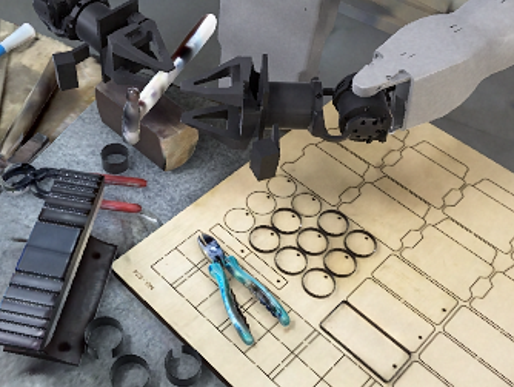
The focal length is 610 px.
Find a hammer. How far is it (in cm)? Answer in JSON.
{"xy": [203, 26], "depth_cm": 81.3}
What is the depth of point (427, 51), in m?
0.72
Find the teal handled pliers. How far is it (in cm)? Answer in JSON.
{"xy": [248, 281], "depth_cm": 77.4}
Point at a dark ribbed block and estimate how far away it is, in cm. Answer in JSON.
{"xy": [39, 306], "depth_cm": 65.8}
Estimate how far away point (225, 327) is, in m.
0.75
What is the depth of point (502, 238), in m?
0.84
